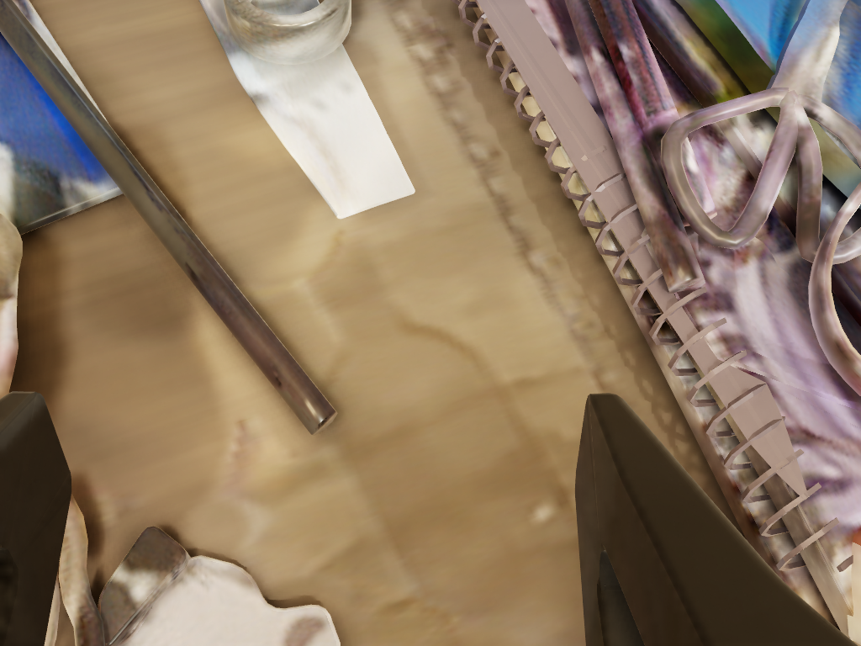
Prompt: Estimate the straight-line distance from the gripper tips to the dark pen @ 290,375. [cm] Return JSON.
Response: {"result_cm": 13.0}

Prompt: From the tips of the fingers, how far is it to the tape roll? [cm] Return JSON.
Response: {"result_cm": 19.3}

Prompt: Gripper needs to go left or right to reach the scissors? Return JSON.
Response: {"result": "right"}

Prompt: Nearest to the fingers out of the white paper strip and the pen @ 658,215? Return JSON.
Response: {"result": "pen"}

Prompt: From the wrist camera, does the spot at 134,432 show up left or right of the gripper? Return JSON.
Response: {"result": "left"}

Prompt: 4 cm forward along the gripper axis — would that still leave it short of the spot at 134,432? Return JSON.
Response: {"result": true}

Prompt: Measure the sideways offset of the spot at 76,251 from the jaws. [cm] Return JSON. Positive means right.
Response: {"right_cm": -7.8}

